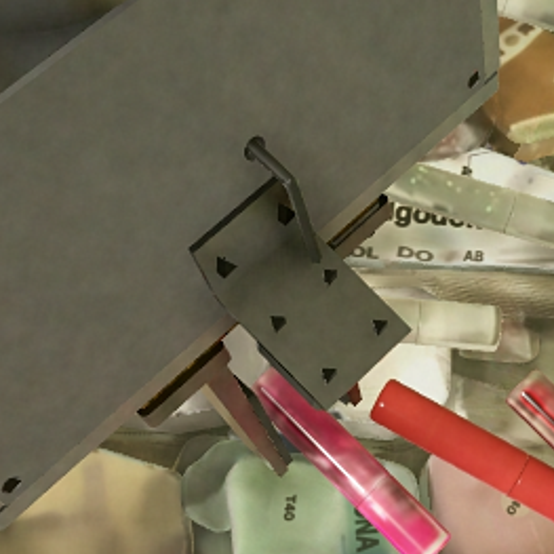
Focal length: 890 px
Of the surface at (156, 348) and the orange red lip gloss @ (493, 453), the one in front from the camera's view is the surface at (156, 348).
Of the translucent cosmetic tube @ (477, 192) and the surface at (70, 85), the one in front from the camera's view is the surface at (70, 85).
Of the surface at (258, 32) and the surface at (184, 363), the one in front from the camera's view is the surface at (258, 32).
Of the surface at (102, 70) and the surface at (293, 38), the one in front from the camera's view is the surface at (102, 70).
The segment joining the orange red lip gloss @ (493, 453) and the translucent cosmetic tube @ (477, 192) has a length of 4 inches.
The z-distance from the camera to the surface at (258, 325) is 8 inches.
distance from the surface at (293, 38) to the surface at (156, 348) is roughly 3 inches
